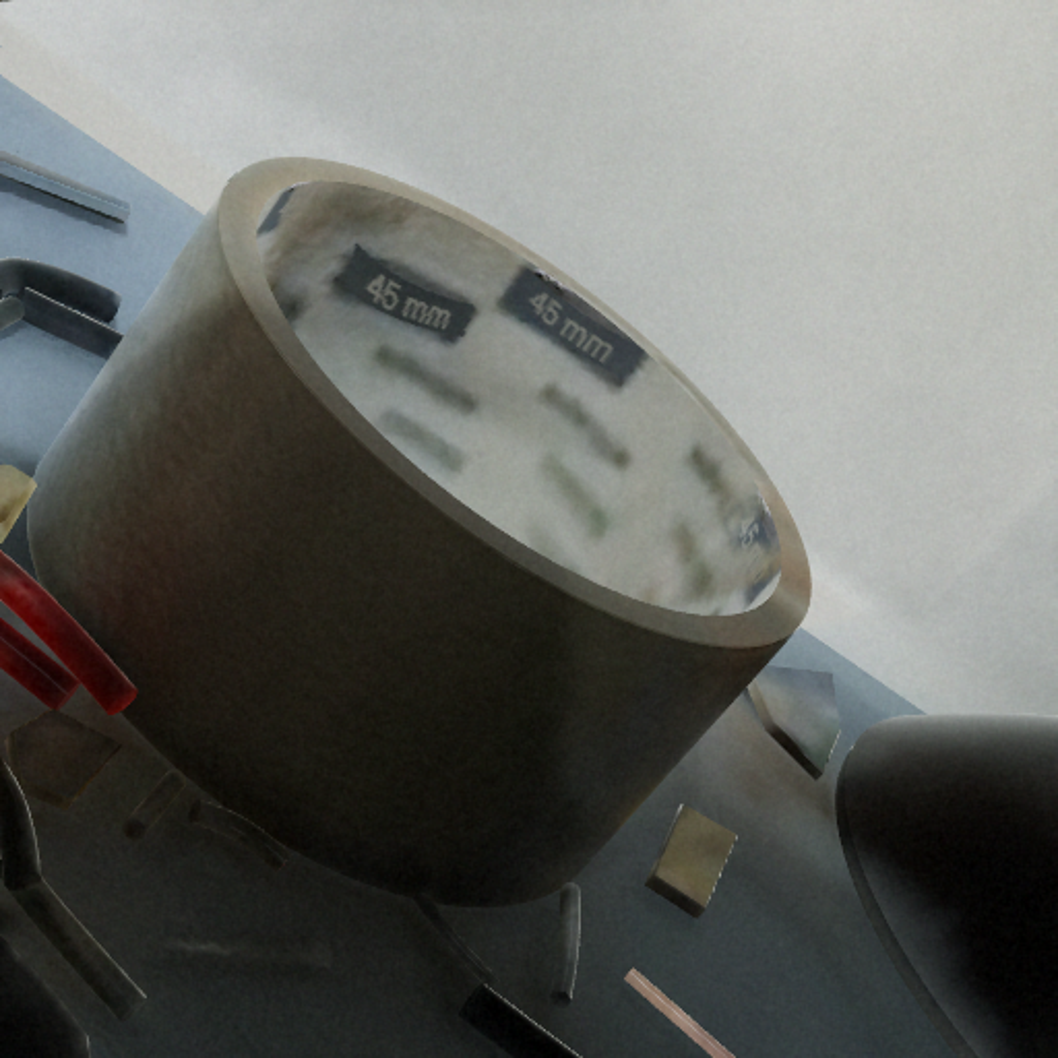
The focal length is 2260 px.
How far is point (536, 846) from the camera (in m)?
0.260
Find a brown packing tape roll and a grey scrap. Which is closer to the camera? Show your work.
Brown packing tape roll: pixel (461, 552), depth ≈ 23.3 cm
Grey scrap: pixel (792, 720), depth ≈ 35.0 cm
Comparison: 23.3 < 35.0
Closer to the camera: brown packing tape roll
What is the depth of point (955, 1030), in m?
0.307
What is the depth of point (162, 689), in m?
0.248
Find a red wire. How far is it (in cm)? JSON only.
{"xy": [118, 691], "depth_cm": 23.9}
